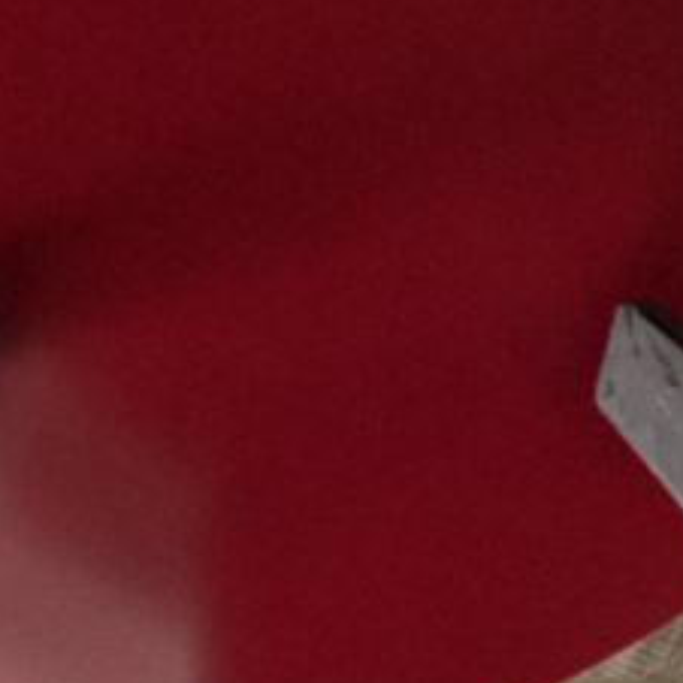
What distance separates the surface at [509, 243] from the surface at [10, 494] (centimeters)? No need to be exact. Spell it out.
Answer: nine centimetres
how far is the surface at [624, 318] from the surface at [542, 101] in real life
[centimeters] No need to be exact. Spell it out.
Answer: three centimetres
Is the surface at [509, 243] less than 14 centimetres from the camera? Reply YES or NO.
Answer: YES
Find the distance between the surface at [548, 176] and the surface at [146, 451]. [centimeters] No need to be exact. Spell it out.
Answer: seven centimetres
